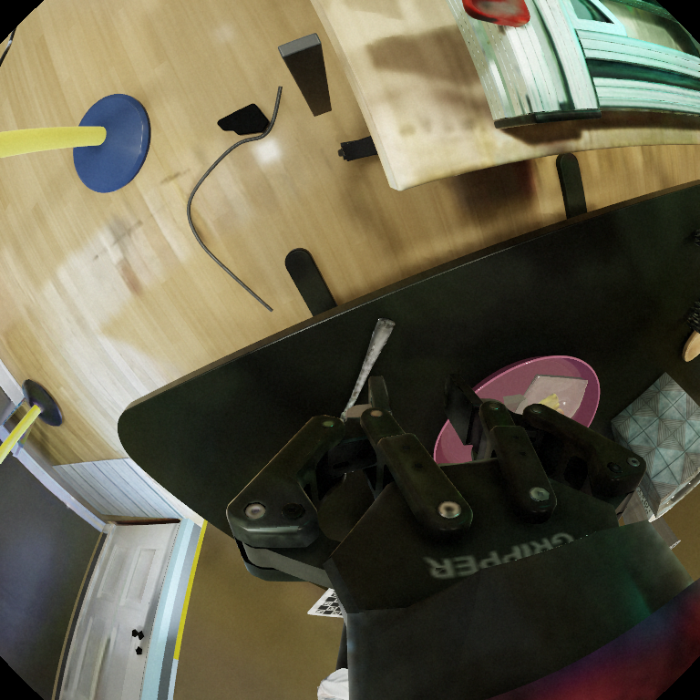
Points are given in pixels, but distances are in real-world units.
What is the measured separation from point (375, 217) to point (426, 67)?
80.9 cm

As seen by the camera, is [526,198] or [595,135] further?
[526,198]

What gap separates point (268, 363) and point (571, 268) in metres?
0.255

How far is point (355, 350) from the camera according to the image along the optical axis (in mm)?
243

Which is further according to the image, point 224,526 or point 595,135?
point 224,526

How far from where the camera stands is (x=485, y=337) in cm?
24.0

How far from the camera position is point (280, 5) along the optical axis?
499 mm

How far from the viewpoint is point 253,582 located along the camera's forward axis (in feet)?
2.773

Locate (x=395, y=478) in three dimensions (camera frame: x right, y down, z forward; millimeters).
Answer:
(13, 36, 85)

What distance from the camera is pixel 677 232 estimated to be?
18.1 centimetres

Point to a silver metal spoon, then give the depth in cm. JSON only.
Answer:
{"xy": [379, 333], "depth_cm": 23.2}

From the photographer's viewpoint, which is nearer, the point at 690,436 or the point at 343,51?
the point at 343,51

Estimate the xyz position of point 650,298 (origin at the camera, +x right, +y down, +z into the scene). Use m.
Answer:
(0.304, -0.052, 0.220)

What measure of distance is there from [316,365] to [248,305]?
0.830 metres

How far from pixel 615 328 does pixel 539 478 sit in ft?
0.894

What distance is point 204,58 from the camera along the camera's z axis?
572mm

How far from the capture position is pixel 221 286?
3.163ft

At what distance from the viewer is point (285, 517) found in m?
0.070
